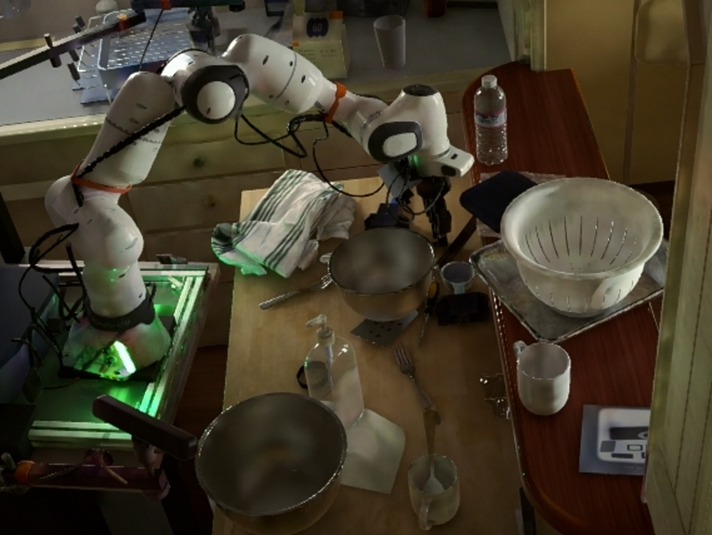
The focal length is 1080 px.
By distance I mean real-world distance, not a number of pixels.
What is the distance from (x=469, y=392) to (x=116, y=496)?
1284 mm

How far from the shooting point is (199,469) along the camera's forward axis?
1791 mm

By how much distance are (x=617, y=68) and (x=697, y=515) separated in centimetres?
246.2

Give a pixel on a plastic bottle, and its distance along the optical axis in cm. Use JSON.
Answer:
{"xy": [496, 154], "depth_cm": 224.8}

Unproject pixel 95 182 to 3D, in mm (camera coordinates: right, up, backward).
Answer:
(-477, 156, -1985)

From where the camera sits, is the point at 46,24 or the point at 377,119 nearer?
the point at 377,119

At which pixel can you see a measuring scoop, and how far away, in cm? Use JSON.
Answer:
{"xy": [479, 312], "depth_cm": 216.6}

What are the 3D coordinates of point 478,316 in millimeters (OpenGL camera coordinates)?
(244, -97, -2161)

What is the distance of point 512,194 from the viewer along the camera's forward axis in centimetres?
215.8

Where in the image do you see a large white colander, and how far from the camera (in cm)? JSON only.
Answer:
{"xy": [601, 288], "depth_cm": 180.0}

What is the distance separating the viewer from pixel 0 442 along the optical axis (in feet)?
6.806

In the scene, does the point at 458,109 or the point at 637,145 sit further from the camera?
the point at 637,145

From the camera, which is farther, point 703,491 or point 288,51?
point 288,51

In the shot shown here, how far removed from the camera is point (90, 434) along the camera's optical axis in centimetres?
208.6

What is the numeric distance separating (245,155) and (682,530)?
1.864m

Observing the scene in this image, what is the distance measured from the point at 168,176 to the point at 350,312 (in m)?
1.028

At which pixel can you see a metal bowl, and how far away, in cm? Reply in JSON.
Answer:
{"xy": [284, 434], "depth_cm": 193.8}

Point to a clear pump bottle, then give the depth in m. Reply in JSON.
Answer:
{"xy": [322, 361], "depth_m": 1.862}

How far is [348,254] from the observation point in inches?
87.82

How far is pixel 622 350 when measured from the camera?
1.847 meters

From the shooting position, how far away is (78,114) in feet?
9.657

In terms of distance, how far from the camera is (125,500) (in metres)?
2.892
